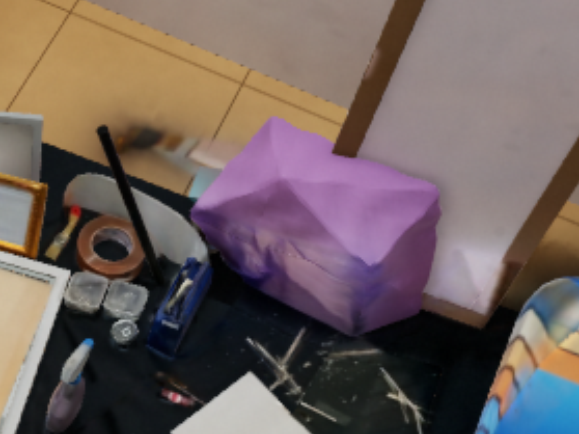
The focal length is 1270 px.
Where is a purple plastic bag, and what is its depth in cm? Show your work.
Pixel: (308, 200)
Edge pixels: (220, 174), (429, 279)
Size in pixels = sqrt((429 - 220)^2 + (279 - 174)^2) = 234 px
Actual size ≈ 45.8 cm
Distance from the camera = focal length * actual size / size in pixels = 1270 * 45.8 / 234 = 248.6 cm
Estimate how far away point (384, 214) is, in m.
2.299
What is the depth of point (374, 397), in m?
2.473
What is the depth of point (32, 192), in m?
2.430
